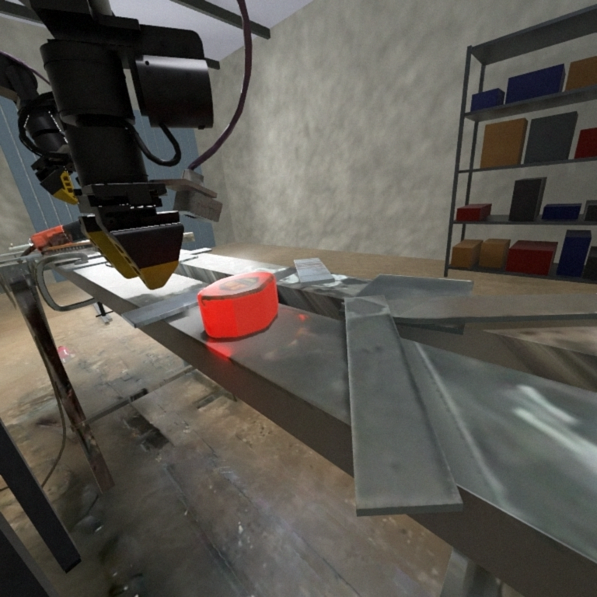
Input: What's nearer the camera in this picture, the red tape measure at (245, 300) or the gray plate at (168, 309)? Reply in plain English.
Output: It looks like the red tape measure is nearer.
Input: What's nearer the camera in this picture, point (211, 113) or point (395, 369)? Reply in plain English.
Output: It looks like point (395, 369) is nearer.
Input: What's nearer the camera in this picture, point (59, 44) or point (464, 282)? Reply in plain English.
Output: It looks like point (59, 44) is nearer.
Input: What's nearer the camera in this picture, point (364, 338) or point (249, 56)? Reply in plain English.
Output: It looks like point (364, 338) is nearer.
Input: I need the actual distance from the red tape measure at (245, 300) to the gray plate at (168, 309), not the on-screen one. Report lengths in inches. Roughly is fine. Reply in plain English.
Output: Somewhere around 5 inches.
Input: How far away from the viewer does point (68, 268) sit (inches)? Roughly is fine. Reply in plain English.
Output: 22 inches from the camera.
